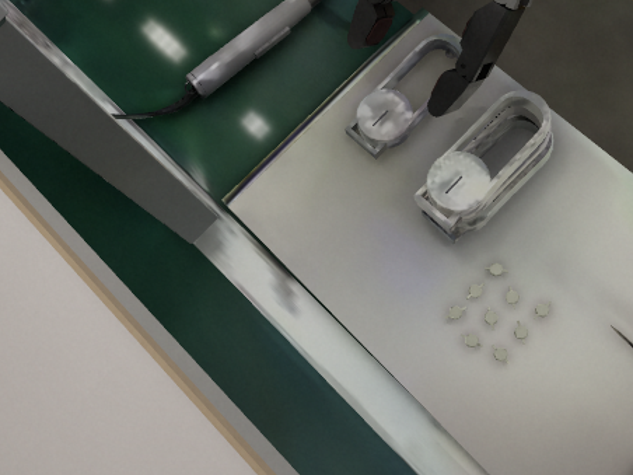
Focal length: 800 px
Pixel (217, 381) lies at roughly 84 cm from the camera.
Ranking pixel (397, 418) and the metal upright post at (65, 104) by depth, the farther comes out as pixel (397, 418).
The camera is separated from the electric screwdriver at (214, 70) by 90 cm.
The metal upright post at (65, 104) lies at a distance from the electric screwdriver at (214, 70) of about 35 cm.
